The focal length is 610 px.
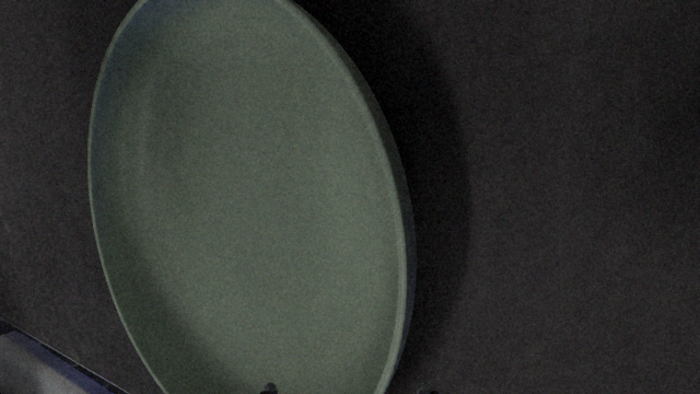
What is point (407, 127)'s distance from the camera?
207mm

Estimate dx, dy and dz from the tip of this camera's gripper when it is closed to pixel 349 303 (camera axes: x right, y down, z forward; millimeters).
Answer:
(0, -4, 108)

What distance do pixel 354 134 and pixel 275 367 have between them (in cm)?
11.7

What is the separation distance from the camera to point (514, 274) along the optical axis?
190 millimetres

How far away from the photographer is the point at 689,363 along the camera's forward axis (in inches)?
6.32

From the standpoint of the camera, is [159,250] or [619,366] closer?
[619,366]

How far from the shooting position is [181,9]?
0.840 ft

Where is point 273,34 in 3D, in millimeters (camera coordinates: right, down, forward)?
(-29, -63, 236)

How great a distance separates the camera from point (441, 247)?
0.206m

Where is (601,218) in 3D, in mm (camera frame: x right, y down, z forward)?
(70, 6, 169)

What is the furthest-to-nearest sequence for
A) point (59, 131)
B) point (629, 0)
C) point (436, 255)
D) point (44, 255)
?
point (44, 255), point (59, 131), point (436, 255), point (629, 0)

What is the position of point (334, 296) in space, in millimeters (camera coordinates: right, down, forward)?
(-6, 39, 240)

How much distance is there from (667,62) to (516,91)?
1.60 inches

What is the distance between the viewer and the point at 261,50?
0.799ft

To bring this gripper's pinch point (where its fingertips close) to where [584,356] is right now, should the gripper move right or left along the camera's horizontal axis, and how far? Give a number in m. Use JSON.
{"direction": "right", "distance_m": 0.069}

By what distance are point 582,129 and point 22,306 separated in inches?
17.54

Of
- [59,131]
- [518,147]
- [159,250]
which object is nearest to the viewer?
[518,147]

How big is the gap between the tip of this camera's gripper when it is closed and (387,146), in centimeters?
8.3

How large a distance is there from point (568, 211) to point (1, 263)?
457mm

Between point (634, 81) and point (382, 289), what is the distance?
0.109 m

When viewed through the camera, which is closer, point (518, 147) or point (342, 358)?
point (518, 147)

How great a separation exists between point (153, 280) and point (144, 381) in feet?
0.261

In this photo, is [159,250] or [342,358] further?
[159,250]

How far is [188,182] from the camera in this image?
0.292 metres

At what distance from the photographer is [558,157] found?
0.573 ft

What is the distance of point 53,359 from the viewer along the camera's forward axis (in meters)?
0.467

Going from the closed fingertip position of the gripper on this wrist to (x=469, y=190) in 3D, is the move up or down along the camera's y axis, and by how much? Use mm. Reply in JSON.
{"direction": "up", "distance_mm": 47}
